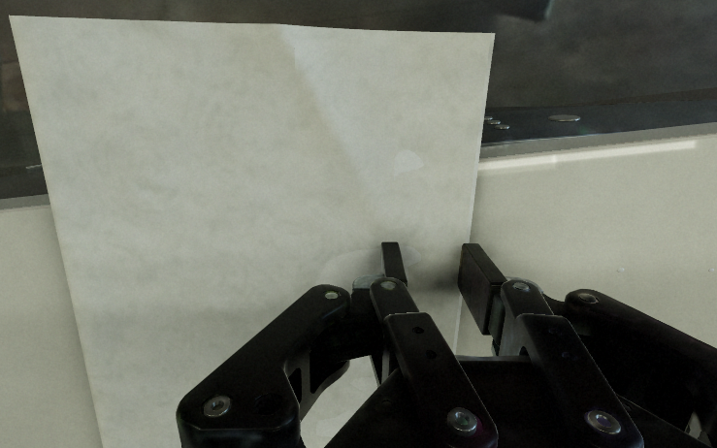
Q: How much larger is the depth of pixel (379,344) than that of pixel (257,354)? No need to be exact.
A: 3 cm
Q: Is the gap between the camera and pixel (279,240) smaller than 20 cm?
A: yes
Q: Report the depth value at pixel (576,60). No need to be exact.
A: 93 cm
Q: how far away is pixel (84,304) from the camera in this shot
No need to be exact.
A: 18 cm
